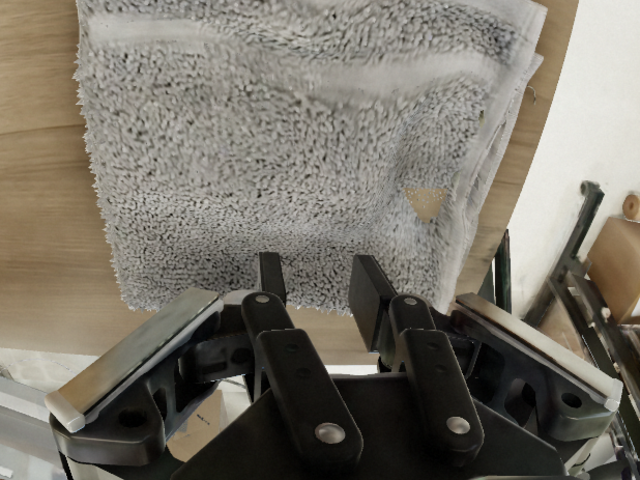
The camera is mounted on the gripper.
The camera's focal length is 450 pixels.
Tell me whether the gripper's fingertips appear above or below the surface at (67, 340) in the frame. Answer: The gripper's fingertips appear above the surface at (67, 340) in the frame.
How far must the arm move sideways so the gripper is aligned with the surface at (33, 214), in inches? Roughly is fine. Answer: From here, 5 in to the left.
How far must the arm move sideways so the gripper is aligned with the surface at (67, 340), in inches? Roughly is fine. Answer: From here, 6 in to the left.
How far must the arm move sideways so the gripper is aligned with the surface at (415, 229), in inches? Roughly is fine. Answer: From here, 2 in to the right.
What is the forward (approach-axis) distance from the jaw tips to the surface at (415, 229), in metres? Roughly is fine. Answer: The surface at (415, 229): 0.04 m.
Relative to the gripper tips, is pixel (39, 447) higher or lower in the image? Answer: Pixel (39, 447) is lower in the image.
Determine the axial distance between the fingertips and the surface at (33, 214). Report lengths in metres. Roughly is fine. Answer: About 0.05 m, forward only.
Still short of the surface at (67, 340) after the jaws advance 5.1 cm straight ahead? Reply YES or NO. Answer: YES
